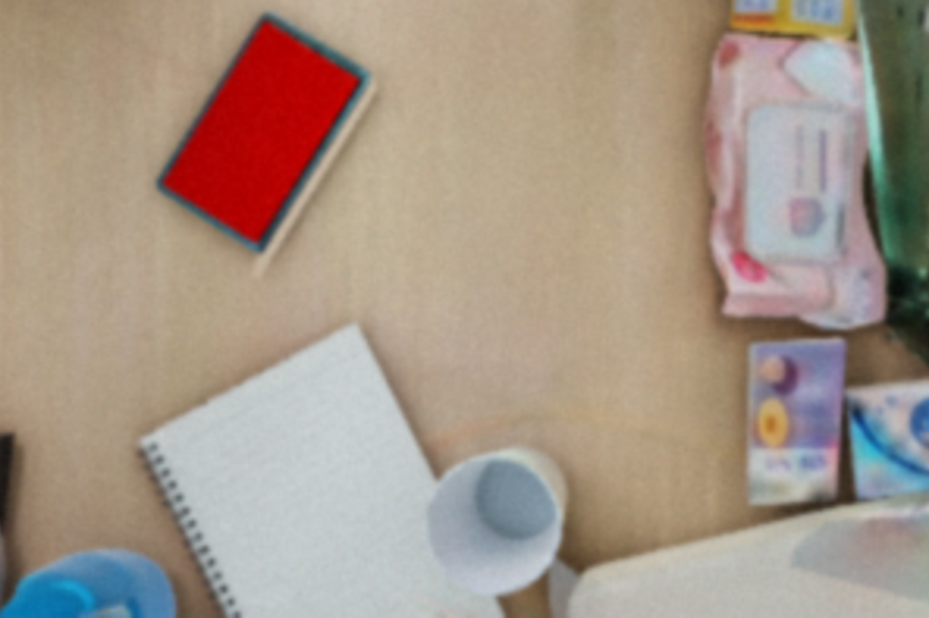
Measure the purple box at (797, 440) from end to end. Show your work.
Real span: about 9.0 cm
Opposite edges: (797, 341), (797, 501)
Span in the image = 501 - 341 = 160 px
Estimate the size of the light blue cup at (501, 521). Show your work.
Real span: about 7.7 cm
Opposite edges: (426, 541), (564, 506)
Span in the image = sqrt((564 - 426)^2 + (541 - 506)^2) = 142 px
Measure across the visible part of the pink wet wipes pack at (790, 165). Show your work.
Real span: about 16.6 cm
Opposite edges: (780, 37), (803, 319)
Span in the image = sqrt((803 - 780)^2 + (319 - 37)^2) = 283 px
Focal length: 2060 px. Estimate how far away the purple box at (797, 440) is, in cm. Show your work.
Depth = focal length * real span / span in the image = 2060 * 9.0 / 160 = 115.9 cm
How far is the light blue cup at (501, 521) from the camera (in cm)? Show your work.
Depth = focal length * real span / span in the image = 2060 * 7.7 / 142 = 111.7 cm
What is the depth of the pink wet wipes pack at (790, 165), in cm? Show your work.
Depth = focal length * real span / span in the image = 2060 * 16.6 / 283 = 120.8 cm
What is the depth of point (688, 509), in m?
1.21
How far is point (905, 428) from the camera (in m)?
1.17
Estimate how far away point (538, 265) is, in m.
1.23
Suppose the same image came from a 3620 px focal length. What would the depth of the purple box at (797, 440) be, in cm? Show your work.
Depth = focal length * real span / span in the image = 3620 * 9.0 / 160 = 203.6 cm
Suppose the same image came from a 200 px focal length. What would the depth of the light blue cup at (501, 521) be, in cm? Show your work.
Depth = focal length * real span / span in the image = 200 * 7.7 / 142 = 10.8 cm
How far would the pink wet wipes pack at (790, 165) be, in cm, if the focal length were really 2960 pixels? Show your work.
Depth = focal length * real span / span in the image = 2960 * 16.6 / 283 = 173.6 cm
